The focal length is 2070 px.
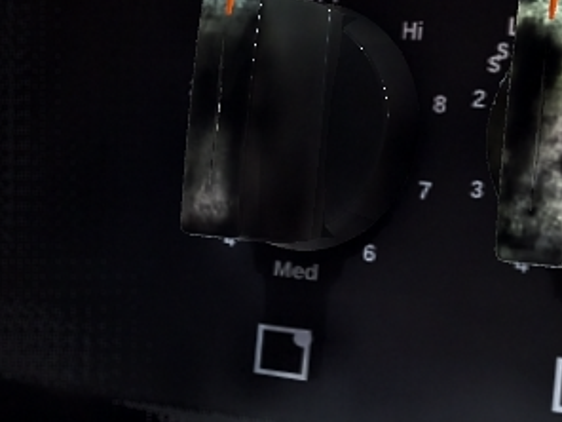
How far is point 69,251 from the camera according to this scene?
49.8 centimetres

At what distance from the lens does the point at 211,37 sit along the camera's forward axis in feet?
1.426

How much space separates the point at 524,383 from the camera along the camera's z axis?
0.437 m

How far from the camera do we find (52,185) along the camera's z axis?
1.646 feet

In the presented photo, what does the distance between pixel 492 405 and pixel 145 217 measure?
0.322 feet

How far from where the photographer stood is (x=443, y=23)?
0.451 metres

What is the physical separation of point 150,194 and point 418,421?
8.7cm

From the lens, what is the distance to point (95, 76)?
49.7 centimetres

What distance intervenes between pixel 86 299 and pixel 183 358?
31 mm

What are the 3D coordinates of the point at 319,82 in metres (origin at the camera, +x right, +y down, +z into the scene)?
(0.008, -0.028, 0.451)

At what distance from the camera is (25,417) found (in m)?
0.510

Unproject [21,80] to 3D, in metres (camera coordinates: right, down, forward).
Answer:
(-0.064, -0.032, 0.508)

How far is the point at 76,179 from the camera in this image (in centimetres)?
49.8

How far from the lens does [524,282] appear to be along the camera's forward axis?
43.8cm

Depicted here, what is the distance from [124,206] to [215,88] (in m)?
0.067

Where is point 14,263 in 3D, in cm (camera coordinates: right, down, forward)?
(-6.6, 1.3, 50.6)
